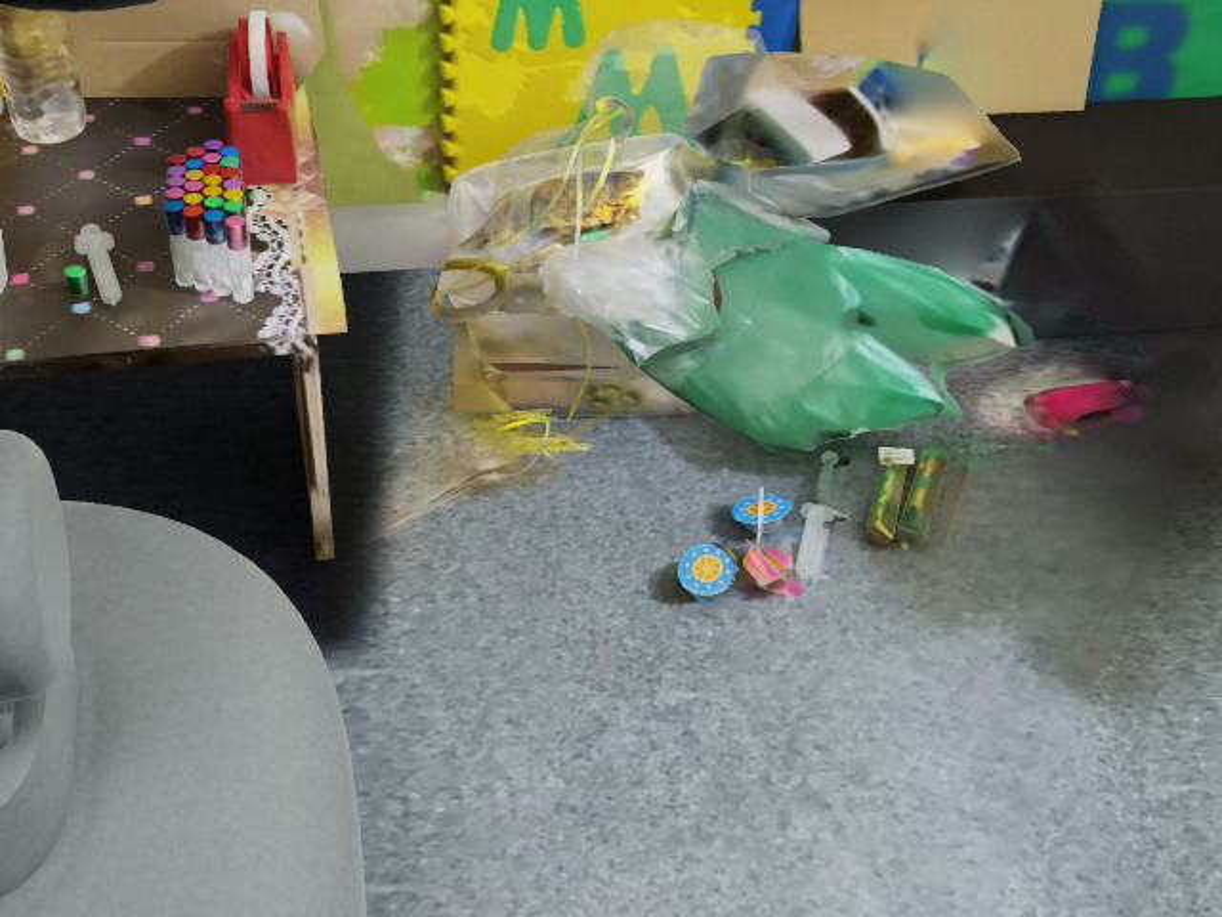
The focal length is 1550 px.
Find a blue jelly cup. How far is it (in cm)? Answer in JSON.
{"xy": [716, 562], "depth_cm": 140.4}
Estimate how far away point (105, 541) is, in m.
1.06
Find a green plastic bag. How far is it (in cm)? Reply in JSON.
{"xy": [886, 362], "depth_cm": 146.9}
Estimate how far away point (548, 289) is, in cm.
140.8
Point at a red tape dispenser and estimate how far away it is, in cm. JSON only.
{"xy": [270, 142], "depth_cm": 137.1}
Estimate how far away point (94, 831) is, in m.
0.88
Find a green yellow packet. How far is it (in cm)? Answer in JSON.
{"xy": [888, 507], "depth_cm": 146.7}
